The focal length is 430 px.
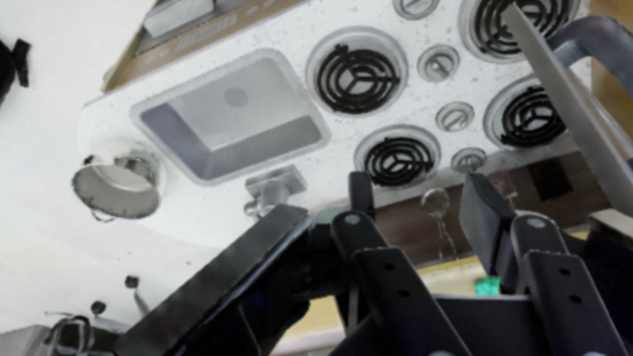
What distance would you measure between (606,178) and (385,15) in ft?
1.329

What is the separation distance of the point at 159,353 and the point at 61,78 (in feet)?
4.638

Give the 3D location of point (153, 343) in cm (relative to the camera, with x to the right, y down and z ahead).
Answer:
(-2.8, 2.8, 7.5)

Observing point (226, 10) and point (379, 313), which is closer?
point (379, 313)

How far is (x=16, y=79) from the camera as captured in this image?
1.264 metres

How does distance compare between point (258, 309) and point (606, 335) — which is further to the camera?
point (258, 309)

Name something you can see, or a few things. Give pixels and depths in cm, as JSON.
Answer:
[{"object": "silver metal pot", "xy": [116, 178], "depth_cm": 72.1}, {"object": "microwave door", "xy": [585, 120], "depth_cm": 17.2}, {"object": "hanging spoon", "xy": [440, 199], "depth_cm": 64.5}]

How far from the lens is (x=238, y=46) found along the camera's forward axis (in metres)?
0.544

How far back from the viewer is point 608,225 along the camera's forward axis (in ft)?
0.366

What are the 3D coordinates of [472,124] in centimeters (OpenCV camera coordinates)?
(22.7, -7.8, 62.6)

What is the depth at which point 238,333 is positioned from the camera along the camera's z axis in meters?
0.082

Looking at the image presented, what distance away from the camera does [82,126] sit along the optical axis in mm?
644

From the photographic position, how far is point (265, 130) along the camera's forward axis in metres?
0.726

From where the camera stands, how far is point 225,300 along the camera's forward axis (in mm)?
90

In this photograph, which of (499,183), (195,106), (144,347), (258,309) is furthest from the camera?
(195,106)

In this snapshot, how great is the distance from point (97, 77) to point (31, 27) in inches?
7.43

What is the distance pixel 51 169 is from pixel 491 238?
1.707 m

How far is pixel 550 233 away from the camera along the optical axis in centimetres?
11.5
